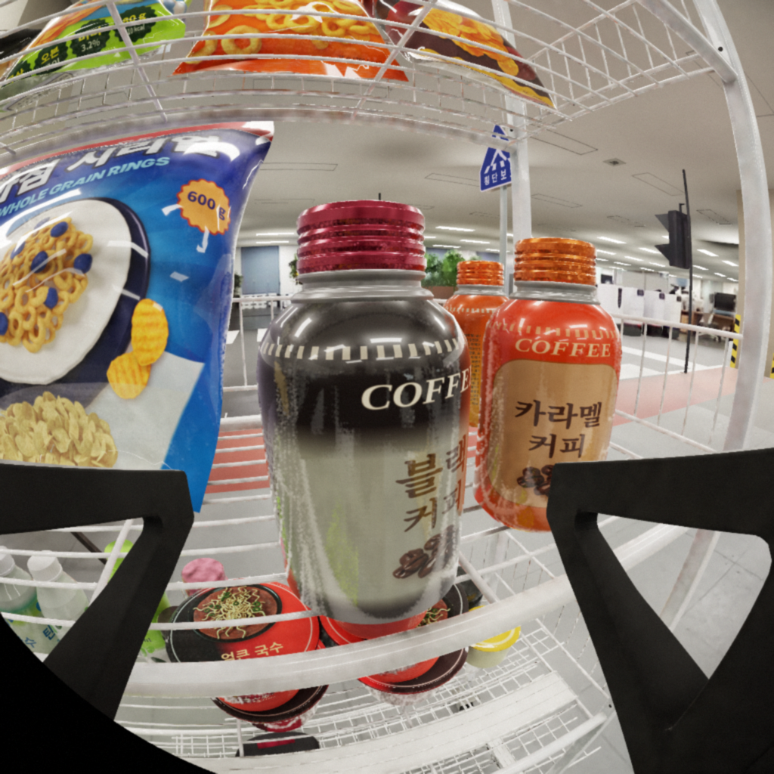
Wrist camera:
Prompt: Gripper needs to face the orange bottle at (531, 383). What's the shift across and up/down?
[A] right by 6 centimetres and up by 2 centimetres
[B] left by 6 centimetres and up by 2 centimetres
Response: [A] right by 6 centimetres and up by 2 centimetres

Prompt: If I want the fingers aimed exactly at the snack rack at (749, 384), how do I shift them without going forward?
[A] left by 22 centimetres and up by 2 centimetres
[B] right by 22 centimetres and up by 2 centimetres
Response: [B] right by 22 centimetres and up by 2 centimetres

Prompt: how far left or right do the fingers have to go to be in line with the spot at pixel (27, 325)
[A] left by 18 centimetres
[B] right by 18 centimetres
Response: [A] left by 18 centimetres

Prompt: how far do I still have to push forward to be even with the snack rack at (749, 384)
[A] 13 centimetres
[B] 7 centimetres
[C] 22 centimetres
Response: [B] 7 centimetres

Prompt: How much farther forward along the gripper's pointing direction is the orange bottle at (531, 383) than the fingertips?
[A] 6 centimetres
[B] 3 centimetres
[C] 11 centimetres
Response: [A] 6 centimetres

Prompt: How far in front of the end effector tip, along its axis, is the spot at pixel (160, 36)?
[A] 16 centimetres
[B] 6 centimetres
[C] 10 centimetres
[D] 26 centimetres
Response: [C] 10 centimetres

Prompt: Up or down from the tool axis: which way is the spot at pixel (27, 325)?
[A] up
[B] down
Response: [A] up

